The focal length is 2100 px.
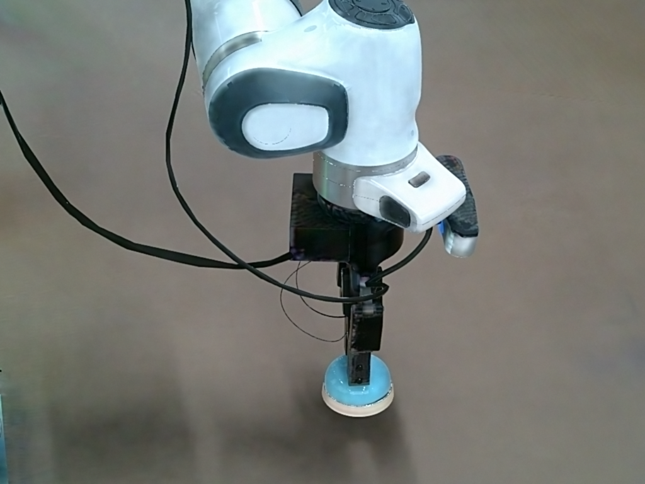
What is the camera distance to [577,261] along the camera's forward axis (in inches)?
84.37

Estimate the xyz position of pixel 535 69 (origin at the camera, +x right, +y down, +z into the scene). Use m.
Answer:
(0.247, -0.200, 2.448)

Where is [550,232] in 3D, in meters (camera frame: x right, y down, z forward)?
(0.236, -0.009, 2.182)

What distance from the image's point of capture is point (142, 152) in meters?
2.299

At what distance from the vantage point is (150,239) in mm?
2168

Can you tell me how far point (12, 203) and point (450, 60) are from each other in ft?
1.844

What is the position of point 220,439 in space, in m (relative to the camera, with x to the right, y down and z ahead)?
(-0.093, 0.180, 1.917)

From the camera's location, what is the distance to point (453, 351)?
2.023m

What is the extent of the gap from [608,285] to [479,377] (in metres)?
0.199

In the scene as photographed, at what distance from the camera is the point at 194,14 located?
5.785 feet

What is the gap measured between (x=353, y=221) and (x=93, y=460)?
13.25 inches

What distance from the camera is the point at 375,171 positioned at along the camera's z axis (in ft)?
5.690

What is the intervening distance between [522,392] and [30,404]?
0.459 m

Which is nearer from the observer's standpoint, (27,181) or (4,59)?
(27,181)

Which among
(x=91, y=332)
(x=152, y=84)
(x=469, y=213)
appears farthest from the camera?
(x=152, y=84)

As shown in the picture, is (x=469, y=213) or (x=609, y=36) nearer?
(x=469, y=213)

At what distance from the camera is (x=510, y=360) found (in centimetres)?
201.4

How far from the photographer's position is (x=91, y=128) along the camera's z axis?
2.334 m

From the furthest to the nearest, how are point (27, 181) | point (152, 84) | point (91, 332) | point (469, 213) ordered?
point (152, 84) → point (27, 181) → point (91, 332) → point (469, 213)

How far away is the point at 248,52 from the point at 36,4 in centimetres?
93.1

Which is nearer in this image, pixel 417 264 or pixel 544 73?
pixel 417 264

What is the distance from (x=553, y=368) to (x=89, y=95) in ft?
2.240

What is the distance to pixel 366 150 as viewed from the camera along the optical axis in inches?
67.88
